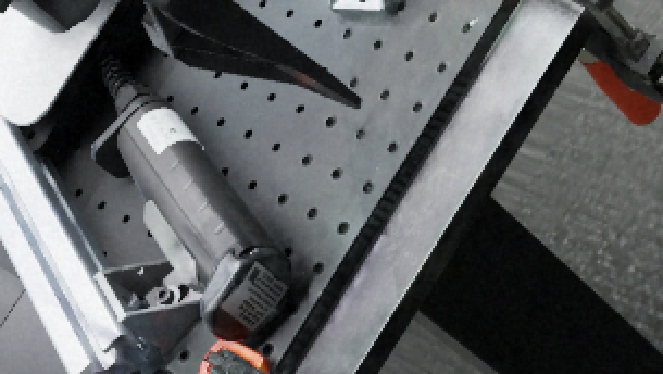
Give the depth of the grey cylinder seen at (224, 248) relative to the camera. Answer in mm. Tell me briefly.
The depth is 919 millimetres.
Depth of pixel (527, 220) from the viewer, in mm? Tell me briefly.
About 1867 millimetres from the camera.
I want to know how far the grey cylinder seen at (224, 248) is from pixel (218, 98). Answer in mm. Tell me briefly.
148 millimetres or so.
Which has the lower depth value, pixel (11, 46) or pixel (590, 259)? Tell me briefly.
It's pixel (11, 46).
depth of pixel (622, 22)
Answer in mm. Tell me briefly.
924 millimetres from the camera.
